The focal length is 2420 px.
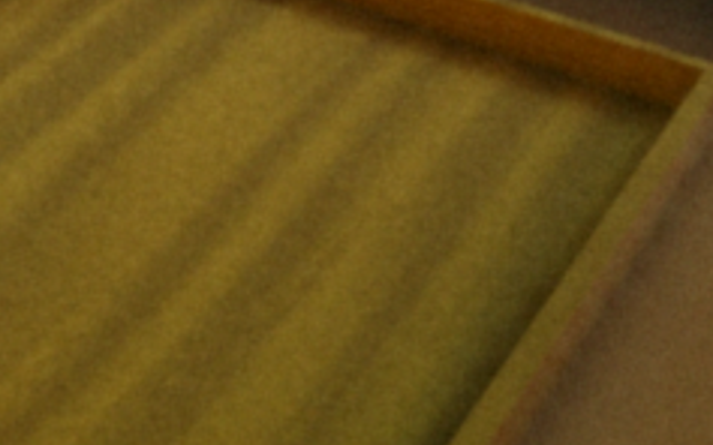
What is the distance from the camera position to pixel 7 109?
0.74 metres

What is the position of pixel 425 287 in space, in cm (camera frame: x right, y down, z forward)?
(2.0, 1.9, 69.5)

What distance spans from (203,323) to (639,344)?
0.14 m

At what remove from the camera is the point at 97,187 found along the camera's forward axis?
709 millimetres

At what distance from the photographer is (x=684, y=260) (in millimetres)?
759

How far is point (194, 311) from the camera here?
0.66m

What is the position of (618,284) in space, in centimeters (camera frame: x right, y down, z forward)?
(7.9, 1.9, 73.5)

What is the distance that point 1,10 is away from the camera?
806 millimetres

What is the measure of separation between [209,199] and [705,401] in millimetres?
156

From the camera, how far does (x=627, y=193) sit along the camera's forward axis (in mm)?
735

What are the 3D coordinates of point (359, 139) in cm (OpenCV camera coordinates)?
(0.1, -2.6, 77.2)

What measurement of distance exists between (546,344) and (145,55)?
0.697 ft

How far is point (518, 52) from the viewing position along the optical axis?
854 millimetres

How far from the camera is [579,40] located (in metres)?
0.84

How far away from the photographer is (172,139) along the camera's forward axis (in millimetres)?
746
